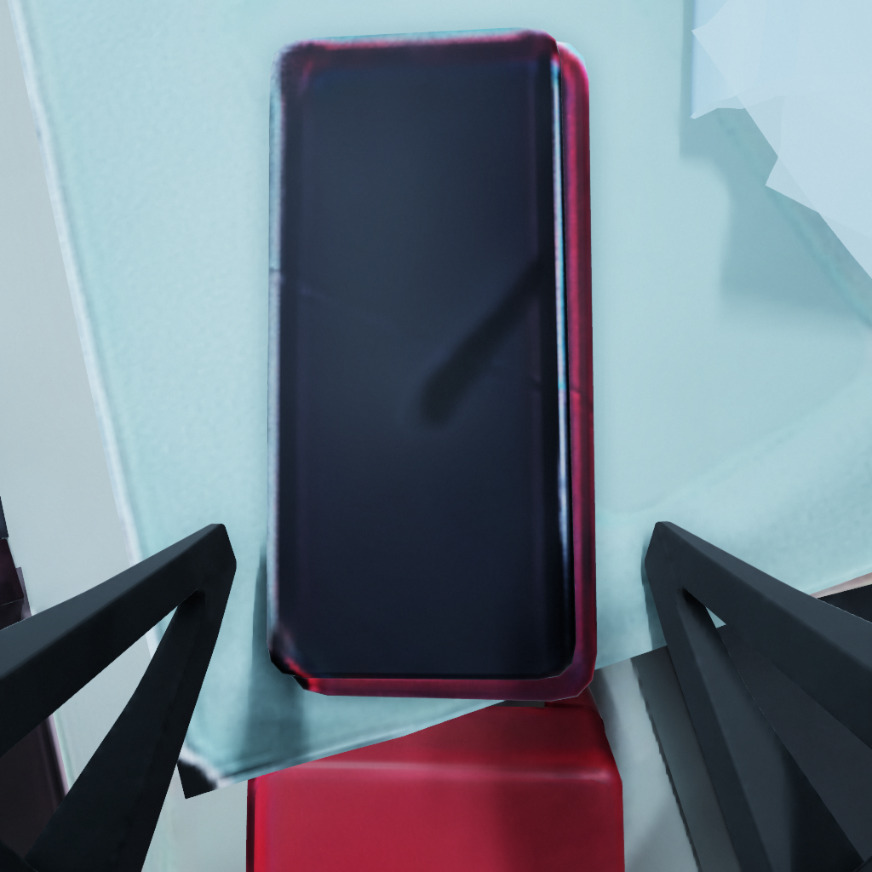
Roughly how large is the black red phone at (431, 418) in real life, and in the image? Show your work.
Physical size: about 17.1 cm
Endpoints: (431, 31), (431, 698)
Apparent size = 698 - 31 = 667 px
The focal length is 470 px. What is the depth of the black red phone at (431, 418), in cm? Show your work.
Distance from the camera = focal length * physical size / apparent size = 470 * 17.1 / 667 = 12.0 cm
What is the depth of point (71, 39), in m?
0.143
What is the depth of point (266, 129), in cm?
13.7
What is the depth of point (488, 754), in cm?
35.5
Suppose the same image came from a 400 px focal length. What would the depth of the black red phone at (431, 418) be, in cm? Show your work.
Distance from the camera = focal length * physical size / apparent size = 400 * 17.1 / 667 = 10.3 cm
